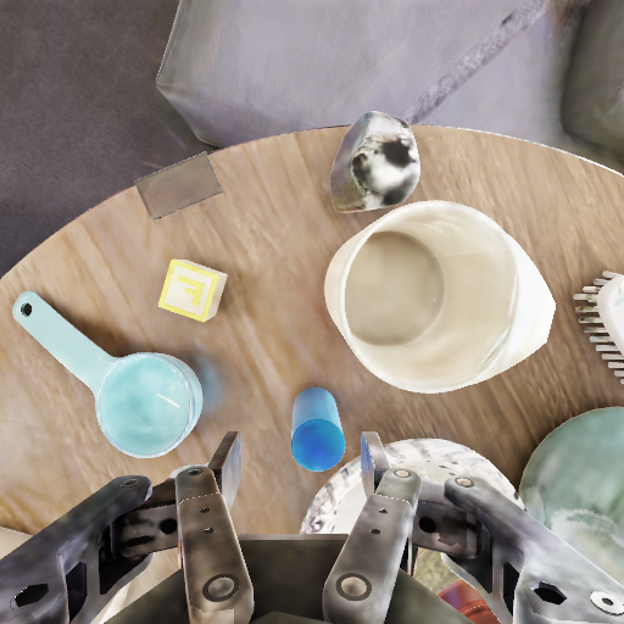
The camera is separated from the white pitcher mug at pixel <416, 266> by 0.253 meters.
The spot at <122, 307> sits 0.259 meters from the camera.
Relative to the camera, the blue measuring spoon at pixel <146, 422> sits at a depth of 0.257 meters.
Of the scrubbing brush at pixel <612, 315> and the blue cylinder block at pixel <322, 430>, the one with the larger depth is the scrubbing brush.
